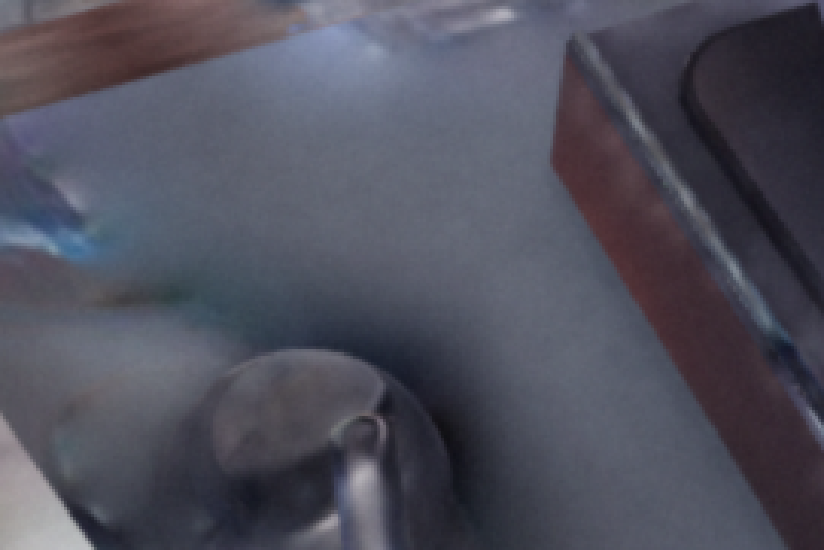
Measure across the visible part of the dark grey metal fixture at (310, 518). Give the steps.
True size ≈ 10.5 cm
Edge pixels: (155, 501), (440, 533)
Apparent size = √((440 - 155)² + (533 - 501)²) = 287 px
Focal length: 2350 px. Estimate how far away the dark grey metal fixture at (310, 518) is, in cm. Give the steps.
Depth = focal length · true size / apparent size = 2350 · 10.5 / 287 = 86.0 cm
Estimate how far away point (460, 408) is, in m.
0.914
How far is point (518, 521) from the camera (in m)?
0.884
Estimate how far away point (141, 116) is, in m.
0.996
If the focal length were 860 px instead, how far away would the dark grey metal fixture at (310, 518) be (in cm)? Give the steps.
Depth = focal length · true size / apparent size = 860 · 10.5 / 287 = 31.5 cm
